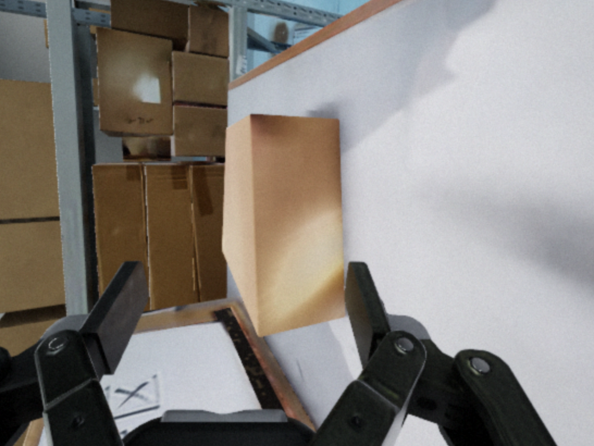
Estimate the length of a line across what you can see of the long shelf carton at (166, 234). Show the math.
True size ~ 13.5 cm
Opposite edges: (147, 236), (192, 233)
Apparent size = sqrt((192 - 147)**2 + (236 - 233)**2) = 45 px
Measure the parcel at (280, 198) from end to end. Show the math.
True size ~ 17.7 cm
Opposite edges: (278, 115), (285, 330)
Apparent size = sqrt((285 - 278)**2 + (330 - 115)**2) = 215 px
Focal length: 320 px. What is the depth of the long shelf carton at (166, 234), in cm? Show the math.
Distance = focal length * true size / apparent size = 320 * 13.5 / 45 = 96.0 cm
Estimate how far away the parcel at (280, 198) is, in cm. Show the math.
Distance = focal length * true size / apparent size = 320 * 17.7 / 215 = 26.3 cm
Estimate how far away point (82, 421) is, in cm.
6.9
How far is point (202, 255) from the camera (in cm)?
105.2
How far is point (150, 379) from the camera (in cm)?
37.6
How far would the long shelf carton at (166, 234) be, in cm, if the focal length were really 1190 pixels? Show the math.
Distance = focal length * true size / apparent size = 1190 * 13.5 / 45 = 357.0 cm
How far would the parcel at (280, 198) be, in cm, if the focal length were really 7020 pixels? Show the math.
Distance = focal length * true size / apparent size = 7020 * 17.7 / 215 = 577.9 cm
